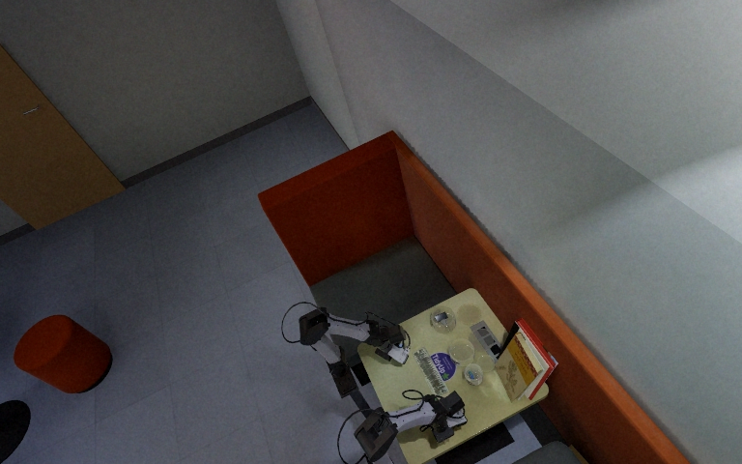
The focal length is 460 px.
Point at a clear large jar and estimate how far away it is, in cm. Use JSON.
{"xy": [450, 322], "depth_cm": 191.6}
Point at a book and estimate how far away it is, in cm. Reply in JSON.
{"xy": [523, 364], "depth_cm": 162.1}
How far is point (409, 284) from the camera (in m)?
2.528
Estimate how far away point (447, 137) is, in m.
1.727
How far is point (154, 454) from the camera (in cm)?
268.8
